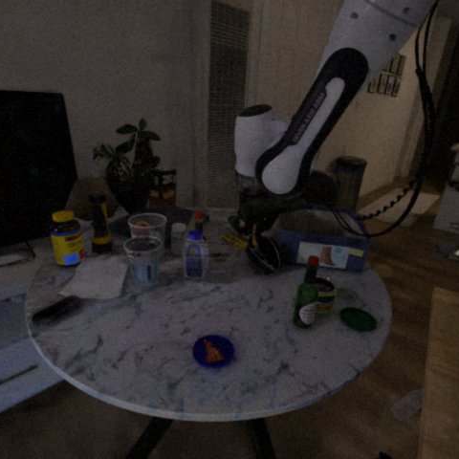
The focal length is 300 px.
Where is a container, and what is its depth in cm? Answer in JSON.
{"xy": [140, 249], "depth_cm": 78.0}
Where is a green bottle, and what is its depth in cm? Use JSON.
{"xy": [306, 290], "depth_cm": 68.4}
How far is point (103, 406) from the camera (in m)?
1.287
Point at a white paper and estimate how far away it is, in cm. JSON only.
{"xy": [101, 284], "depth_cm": 84.1}
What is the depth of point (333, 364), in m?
0.626
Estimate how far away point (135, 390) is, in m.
0.550
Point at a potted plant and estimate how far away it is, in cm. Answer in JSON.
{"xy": [120, 185], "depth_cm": 139.9}
